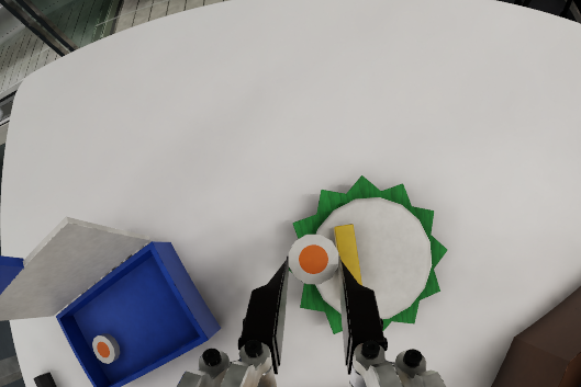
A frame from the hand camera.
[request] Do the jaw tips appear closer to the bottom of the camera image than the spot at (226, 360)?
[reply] no
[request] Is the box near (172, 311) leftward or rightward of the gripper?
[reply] left
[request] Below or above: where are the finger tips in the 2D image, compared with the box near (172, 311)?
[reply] above
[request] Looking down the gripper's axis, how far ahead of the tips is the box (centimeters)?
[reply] 2.0
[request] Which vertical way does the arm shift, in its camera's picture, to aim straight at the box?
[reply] down
